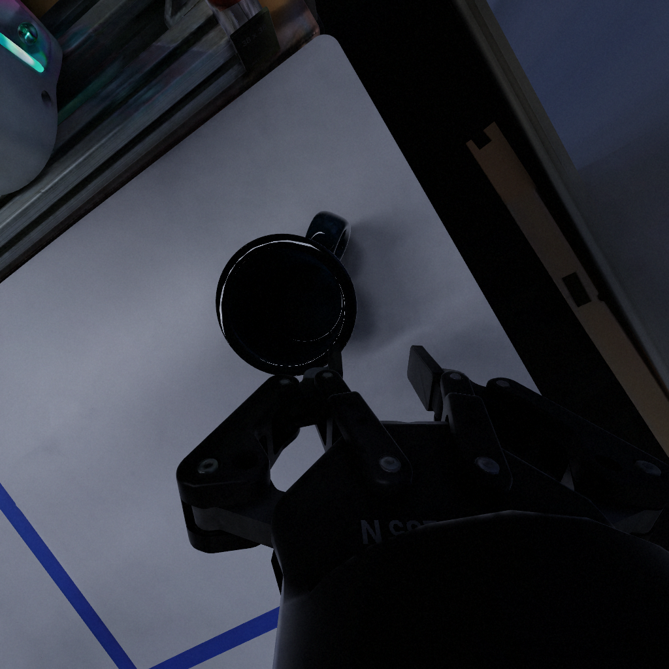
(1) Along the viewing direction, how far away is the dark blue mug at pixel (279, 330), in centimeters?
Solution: Depth: 28.4 cm.
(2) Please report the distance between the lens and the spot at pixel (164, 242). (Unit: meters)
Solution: I'd say 0.296 m.
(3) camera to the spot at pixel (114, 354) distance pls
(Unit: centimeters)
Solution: It's 31.5 cm away.
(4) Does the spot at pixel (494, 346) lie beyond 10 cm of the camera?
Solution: Yes.
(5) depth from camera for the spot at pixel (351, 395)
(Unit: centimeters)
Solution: I'd estimate 10.1 cm.
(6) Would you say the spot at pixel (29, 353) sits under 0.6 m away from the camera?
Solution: Yes.
